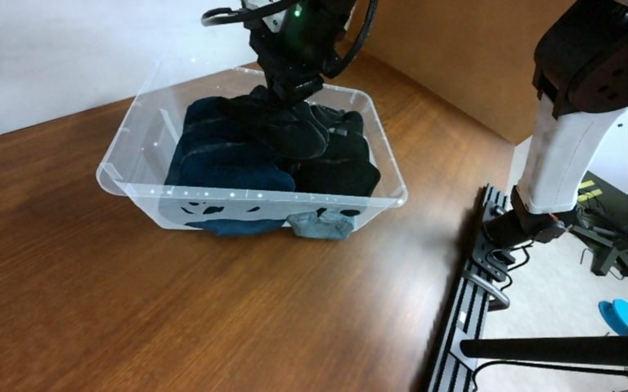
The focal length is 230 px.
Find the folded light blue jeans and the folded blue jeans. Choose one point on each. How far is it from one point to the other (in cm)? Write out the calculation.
Folded light blue jeans: pixel (305, 227), depth ~ 36.8 cm
Folded blue jeans: pixel (244, 227), depth ~ 34.6 cm
Gap in the image plane ~ 9.3 cm
Depth gap = 36.8 - 34.6 = 2.2 cm
Total distance = sqrt(gap in the image plane**2 + depth gap**2) = sqrt(9.3**2 + 2.2**2) = 9.6 cm
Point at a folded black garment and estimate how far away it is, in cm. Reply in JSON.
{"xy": [273, 127], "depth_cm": 26.0}
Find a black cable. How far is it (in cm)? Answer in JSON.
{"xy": [524, 363], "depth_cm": 26.9}
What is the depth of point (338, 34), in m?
0.217
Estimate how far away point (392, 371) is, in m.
0.325
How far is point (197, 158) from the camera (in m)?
0.305
